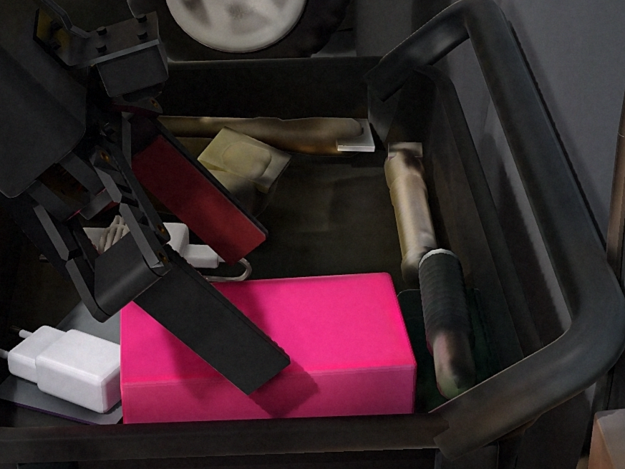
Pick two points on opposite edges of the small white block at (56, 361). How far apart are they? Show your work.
Physical size: about 3.2 cm
Opposite edges: (45, 392), (68, 330)
Apparent size = sqrt((68 - 45)^2 + (392 - 330)^2) = 66 px
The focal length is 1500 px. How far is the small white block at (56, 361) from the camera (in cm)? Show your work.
Depth = focal length * physical size / apparent size = 1500 * 3.2 / 66 = 72.7 cm
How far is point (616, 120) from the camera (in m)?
0.647
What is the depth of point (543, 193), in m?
0.683
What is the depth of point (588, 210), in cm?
70.5
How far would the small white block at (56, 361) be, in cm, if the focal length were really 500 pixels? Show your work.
Depth = focal length * physical size / apparent size = 500 * 3.2 / 66 = 24.2 cm
